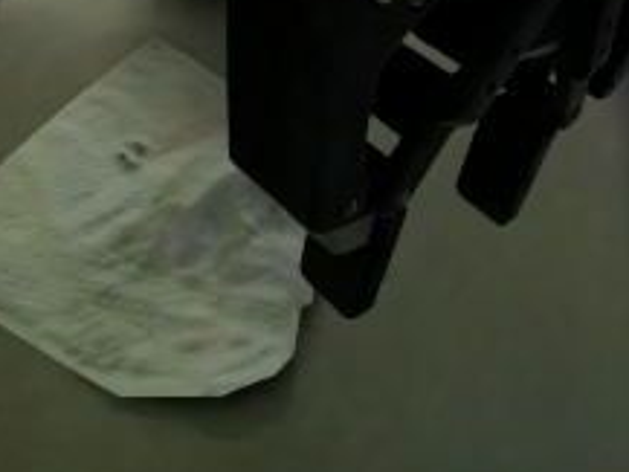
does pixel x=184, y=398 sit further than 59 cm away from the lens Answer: nope
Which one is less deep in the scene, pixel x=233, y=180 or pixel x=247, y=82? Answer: pixel x=247, y=82
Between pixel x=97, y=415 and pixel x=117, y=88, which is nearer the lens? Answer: pixel x=97, y=415
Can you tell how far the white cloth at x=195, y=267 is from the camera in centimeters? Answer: 38.5
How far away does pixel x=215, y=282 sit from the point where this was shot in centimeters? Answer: 38.1
